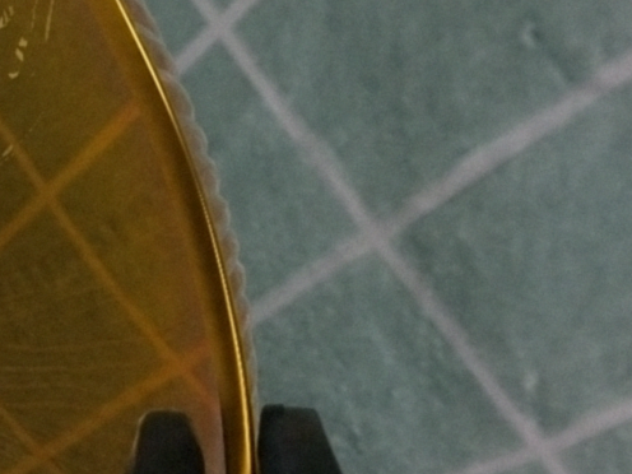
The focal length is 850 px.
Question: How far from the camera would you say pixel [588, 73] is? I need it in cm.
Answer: 11.0 centimeters

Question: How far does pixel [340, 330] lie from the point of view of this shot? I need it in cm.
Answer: 13.7 centimeters

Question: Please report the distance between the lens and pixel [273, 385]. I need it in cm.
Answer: 14.6 centimeters

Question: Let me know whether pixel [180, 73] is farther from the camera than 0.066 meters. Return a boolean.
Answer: true

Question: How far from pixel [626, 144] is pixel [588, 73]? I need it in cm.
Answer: 1.0 centimeters

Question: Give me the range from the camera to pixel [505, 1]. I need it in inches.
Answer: 4.3 inches

